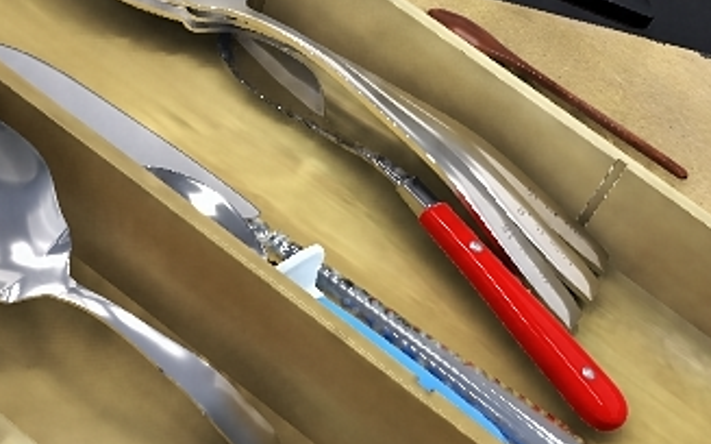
Operator: Is the distance from the camera to the silver serving utensil near [579, 273] smaller than the distance from the camera to the brown wooden spoon near [459, 25]?
Robot: yes
Operator: Is the distance from the camera to the red handled utensil near [507, 297] smaller than the distance from the camera to the surface at [157, 210]?
Robot: no
Operator: Is the distance from the camera to the surface at [29, 360] smaller than the distance from the camera to the surface at [11, 40]?
Robot: yes
